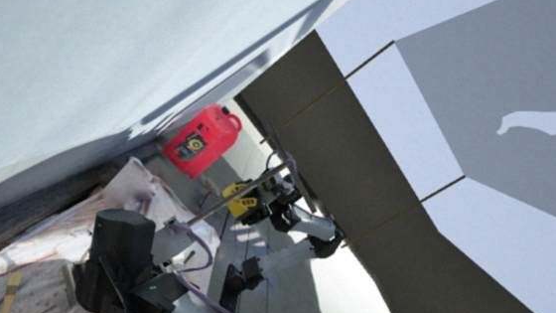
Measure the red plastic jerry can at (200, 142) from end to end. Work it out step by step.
Real size ≈ 33.9 cm
Edge pixels: (176, 166), (231, 114)
Size in pixels = sqrt((231 - 176)^2 + (166 - 114)^2) = 76 px
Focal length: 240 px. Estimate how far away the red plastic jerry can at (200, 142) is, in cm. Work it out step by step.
Distance from the camera = focal length * real size / size in pixels = 240 * 33.9 / 76 = 107.1 cm
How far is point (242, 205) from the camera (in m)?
0.482
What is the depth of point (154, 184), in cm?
87.9
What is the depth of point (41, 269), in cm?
45.5
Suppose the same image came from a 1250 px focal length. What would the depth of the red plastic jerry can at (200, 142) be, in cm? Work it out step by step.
Distance from the camera = focal length * real size / size in pixels = 1250 * 33.9 / 76 = 557.6 cm
